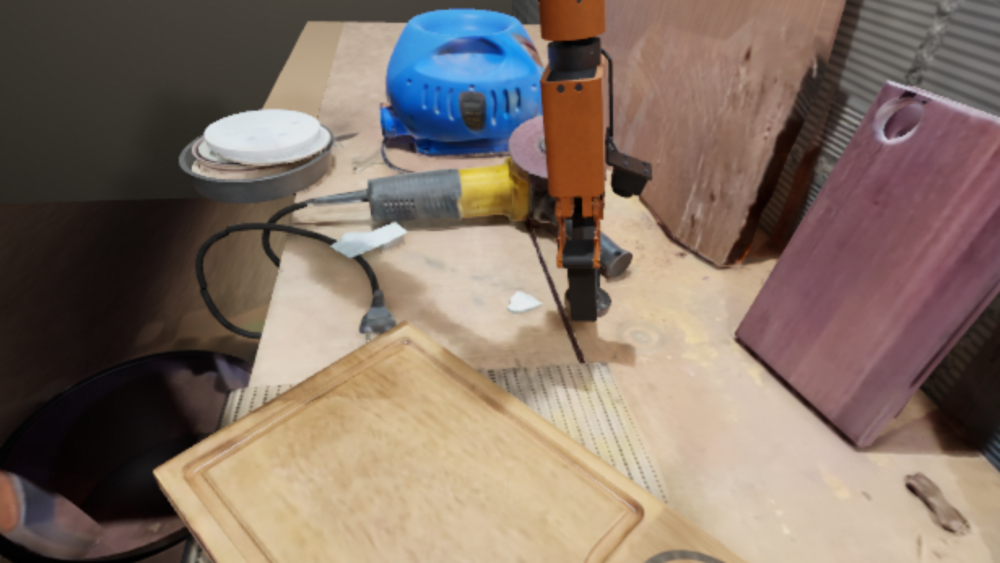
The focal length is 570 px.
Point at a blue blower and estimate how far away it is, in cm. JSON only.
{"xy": [464, 70], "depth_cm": 78.4}
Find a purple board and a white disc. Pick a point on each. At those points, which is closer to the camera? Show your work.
Purple board: at (968, 181), depth ≈ 38.2 cm
White disc: at (243, 142), depth ≈ 73.0 cm
Compare the depths: 38.2 < 73.0
Closer to the camera: purple board
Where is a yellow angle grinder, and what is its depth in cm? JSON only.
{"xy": [527, 186], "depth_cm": 66.4}
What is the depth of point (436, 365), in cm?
47.5
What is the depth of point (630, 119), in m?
0.790
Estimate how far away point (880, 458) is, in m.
0.441
